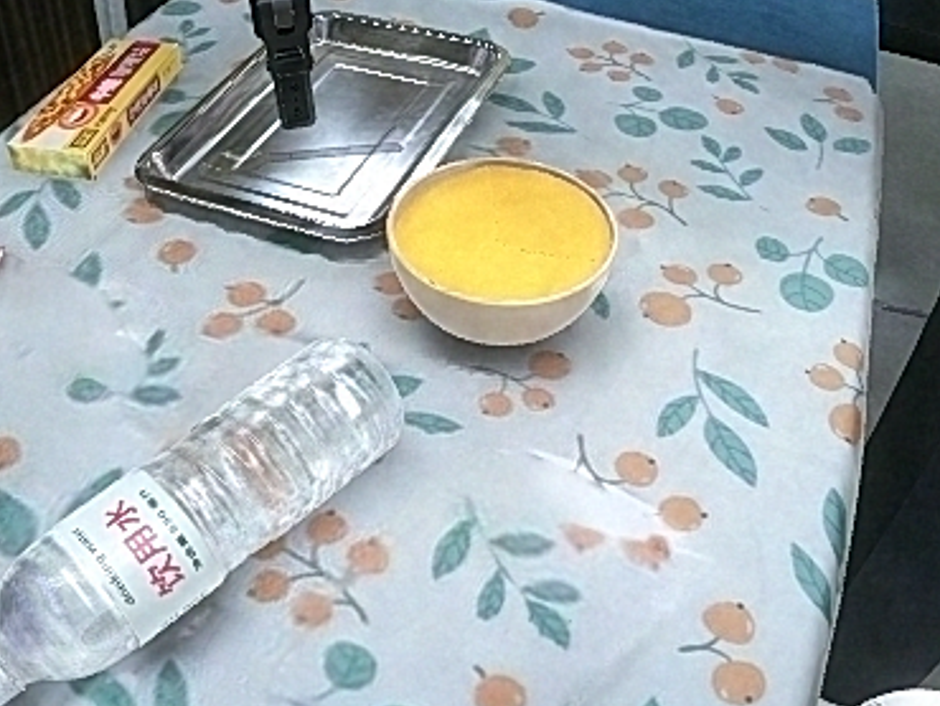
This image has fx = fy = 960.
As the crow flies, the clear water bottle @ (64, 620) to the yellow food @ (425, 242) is 10.1 inches.
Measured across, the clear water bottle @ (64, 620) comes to 2.2 inches.
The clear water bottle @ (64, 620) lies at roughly 12.8 inches from the camera.
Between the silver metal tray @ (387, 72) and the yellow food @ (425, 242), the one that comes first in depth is the yellow food.
